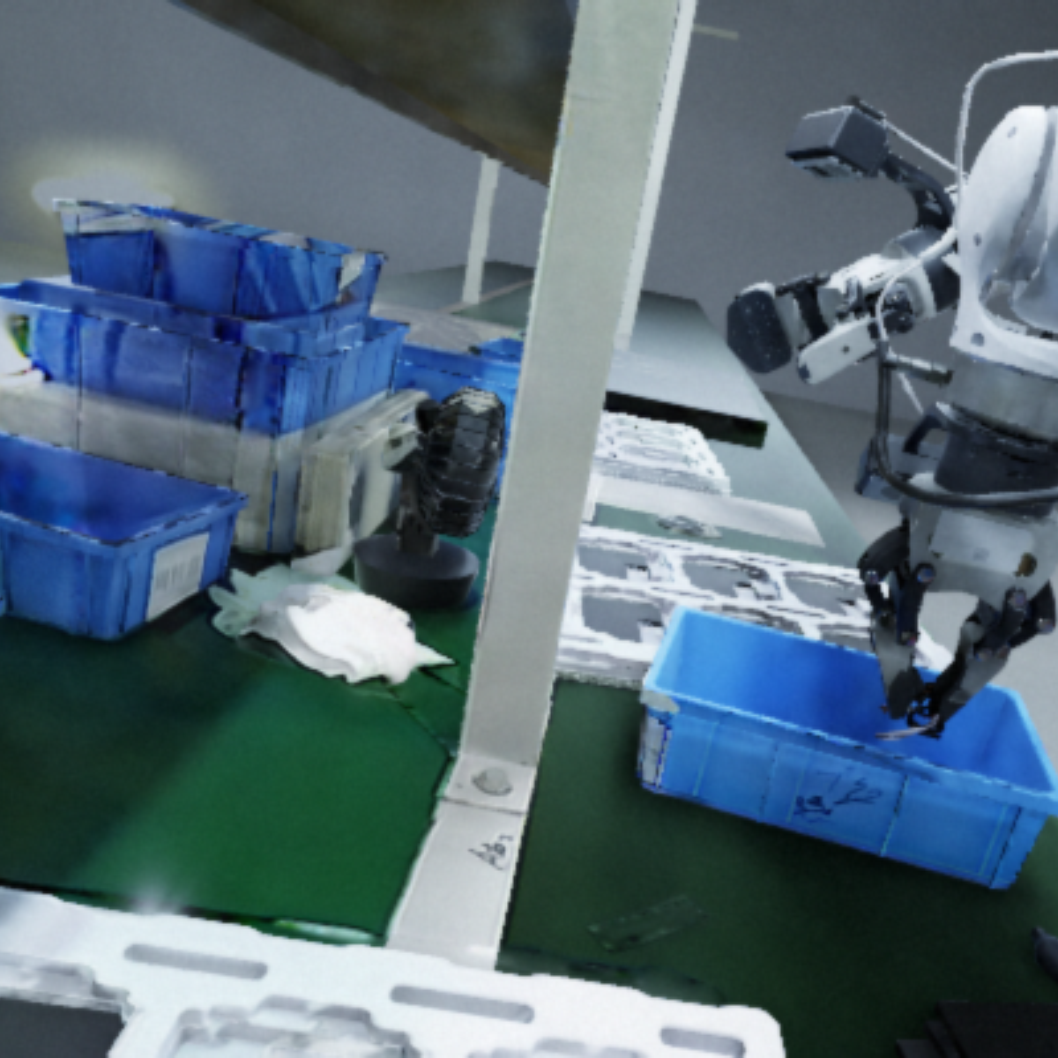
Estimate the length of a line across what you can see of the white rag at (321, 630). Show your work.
Physical size: about 9.9 cm
Endpoints: (257, 614), (417, 654)
Apparent size = sqrt((417 - 257)^2 + (654 - 614)^2) = 165 px
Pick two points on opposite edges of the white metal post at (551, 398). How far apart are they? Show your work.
Physical size: about 4.1 cm
Endpoints: (515, 392), (602, 408)
Apparent size = sqrt((602 - 515)^2 + (408 - 392)^2) = 88 px
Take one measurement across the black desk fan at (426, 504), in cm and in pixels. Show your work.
Physical size: about 14.9 cm
Endpoints: (405, 607), (450, 394)
Apparent size = sqrt((450 - 405)^2 + (607 - 394)^2) = 218 px
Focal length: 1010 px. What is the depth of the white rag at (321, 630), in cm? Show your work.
Distance from the camera = focal length * physical size / apparent size = 1010 * 9.9 / 165 = 60.6 cm
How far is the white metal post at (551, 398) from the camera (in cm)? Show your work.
Distance from the camera = focal length * physical size / apparent size = 1010 * 4.1 / 88 = 47.1 cm
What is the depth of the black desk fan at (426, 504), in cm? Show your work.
Distance from the camera = focal length * physical size / apparent size = 1010 * 14.9 / 218 = 69.0 cm
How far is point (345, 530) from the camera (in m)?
0.722
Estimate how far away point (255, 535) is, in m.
0.735
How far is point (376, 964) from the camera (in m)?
0.350
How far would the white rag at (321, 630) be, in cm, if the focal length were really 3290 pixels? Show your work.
Distance from the camera = focal length * physical size / apparent size = 3290 * 9.9 / 165 = 197.4 cm
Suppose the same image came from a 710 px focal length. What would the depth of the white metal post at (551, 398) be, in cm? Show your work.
Distance from the camera = focal length * physical size / apparent size = 710 * 4.1 / 88 = 33.1 cm
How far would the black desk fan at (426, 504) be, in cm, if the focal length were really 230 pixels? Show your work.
Distance from the camera = focal length * physical size / apparent size = 230 * 14.9 / 218 = 15.7 cm
